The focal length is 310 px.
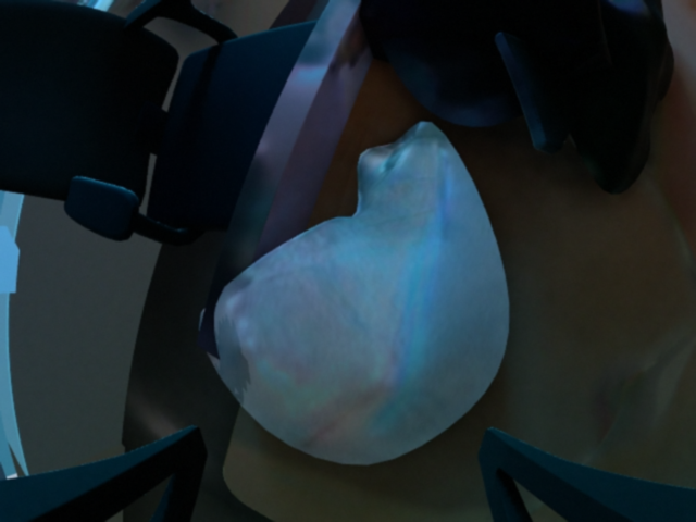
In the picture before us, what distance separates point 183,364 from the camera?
118.5 centimetres

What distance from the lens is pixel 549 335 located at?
0.665ft

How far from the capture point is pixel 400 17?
0.580 feet

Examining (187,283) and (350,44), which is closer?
(350,44)

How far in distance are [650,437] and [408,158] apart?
0.341 m

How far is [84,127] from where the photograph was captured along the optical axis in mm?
383

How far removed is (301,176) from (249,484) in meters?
0.309

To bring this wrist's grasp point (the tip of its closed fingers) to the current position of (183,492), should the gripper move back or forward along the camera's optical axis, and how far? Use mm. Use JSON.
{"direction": "back", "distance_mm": 20}

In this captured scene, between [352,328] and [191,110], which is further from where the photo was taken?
[191,110]

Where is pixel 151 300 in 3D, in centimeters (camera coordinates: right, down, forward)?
(-90.4, 18.3, 124.8)

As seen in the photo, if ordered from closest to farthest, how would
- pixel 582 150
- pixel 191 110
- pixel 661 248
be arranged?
1. pixel 582 150
2. pixel 661 248
3. pixel 191 110

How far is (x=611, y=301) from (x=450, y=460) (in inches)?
7.31

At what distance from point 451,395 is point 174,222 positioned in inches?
21.94

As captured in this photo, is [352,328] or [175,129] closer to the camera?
[352,328]

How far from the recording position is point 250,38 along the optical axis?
513 mm

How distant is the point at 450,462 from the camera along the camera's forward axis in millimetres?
216

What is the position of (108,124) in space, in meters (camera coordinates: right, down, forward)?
(-0.446, -0.254, 0.427)

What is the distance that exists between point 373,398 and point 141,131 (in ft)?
2.100

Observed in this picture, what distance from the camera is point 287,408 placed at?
0.594 feet

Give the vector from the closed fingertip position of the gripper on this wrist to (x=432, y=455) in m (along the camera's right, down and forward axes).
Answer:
(0.072, 0.099, 0.131)

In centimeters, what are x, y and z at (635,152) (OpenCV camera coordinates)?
(19.2, -7.2, 13.9)

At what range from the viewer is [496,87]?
0.566 feet

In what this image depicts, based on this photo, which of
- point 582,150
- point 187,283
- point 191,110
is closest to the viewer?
point 582,150

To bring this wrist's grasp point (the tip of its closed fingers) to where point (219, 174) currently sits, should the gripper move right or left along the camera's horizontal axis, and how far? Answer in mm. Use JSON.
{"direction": "left", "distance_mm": 224}

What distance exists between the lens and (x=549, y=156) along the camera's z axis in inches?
8.16

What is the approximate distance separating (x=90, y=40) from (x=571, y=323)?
80.5 cm

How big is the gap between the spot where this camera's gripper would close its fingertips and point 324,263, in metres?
0.110
